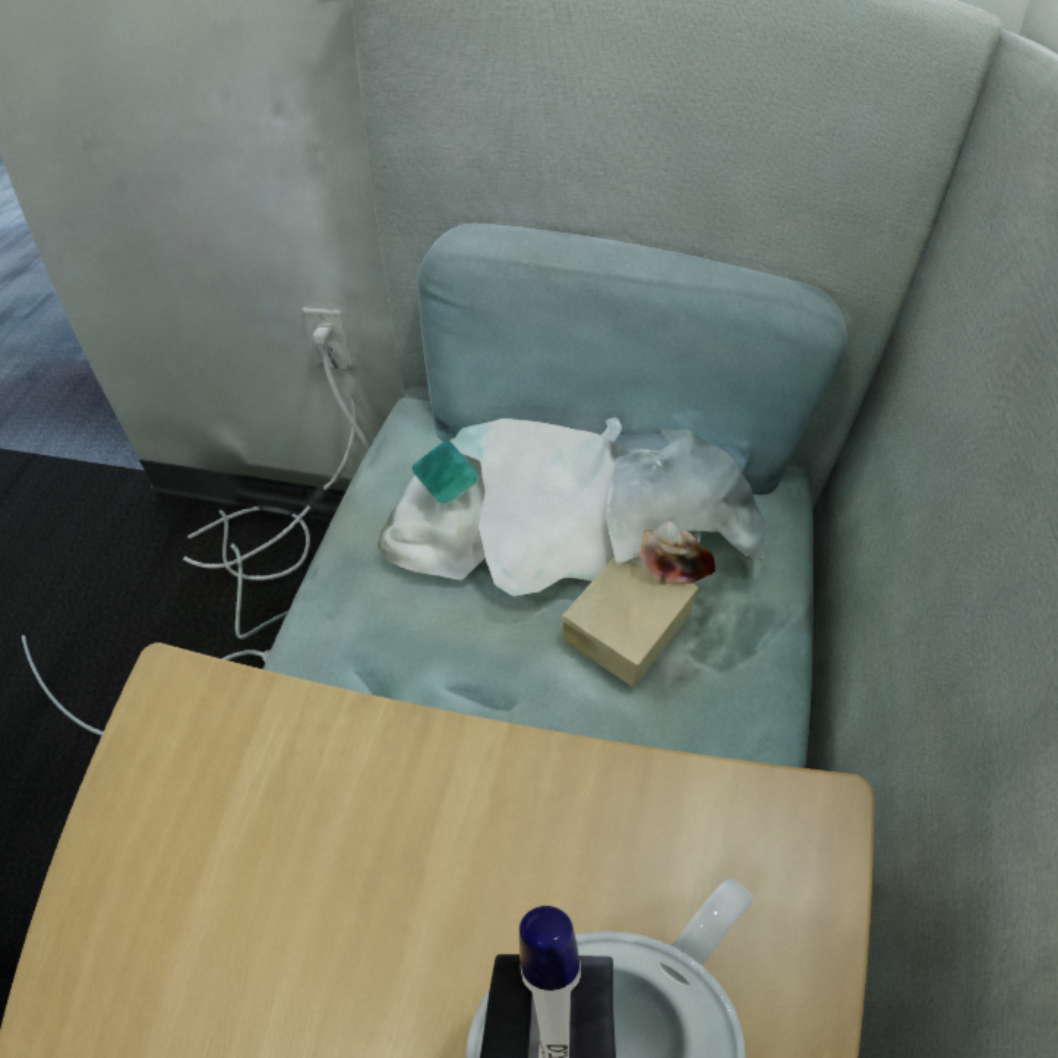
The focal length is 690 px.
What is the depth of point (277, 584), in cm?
132.7
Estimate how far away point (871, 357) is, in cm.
77.9
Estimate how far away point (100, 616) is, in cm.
125.4
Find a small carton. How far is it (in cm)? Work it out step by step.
Pixel: (600, 616)
Edge pixels: (591, 583), (668, 642)
Size in pixels = sqrt((668 - 591)**2 + (642 - 583)**2) = 97 px
Real size ~ 10.3 cm
Distance = focal length * real size / size in pixels = 690 * 10.3 / 97 = 73.3 cm
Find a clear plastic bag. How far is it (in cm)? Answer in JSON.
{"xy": [695, 486], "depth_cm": 74.1}
